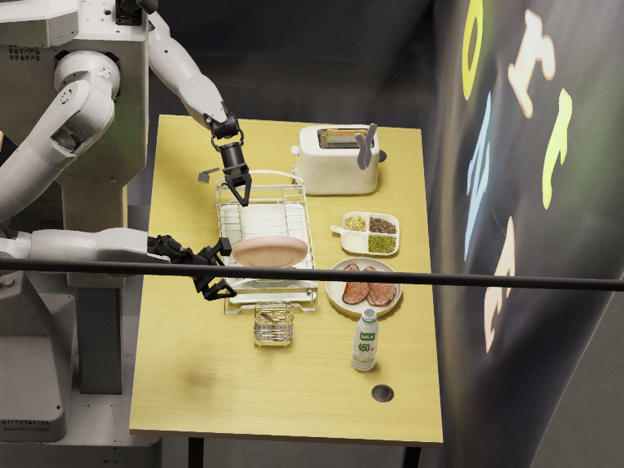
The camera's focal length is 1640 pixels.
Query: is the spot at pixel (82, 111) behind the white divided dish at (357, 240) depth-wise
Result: No.
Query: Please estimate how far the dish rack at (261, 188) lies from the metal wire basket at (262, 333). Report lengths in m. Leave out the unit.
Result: 0.50
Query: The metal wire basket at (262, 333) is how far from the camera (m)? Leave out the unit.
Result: 4.38
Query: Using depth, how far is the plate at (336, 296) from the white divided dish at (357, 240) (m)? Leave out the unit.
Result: 0.23
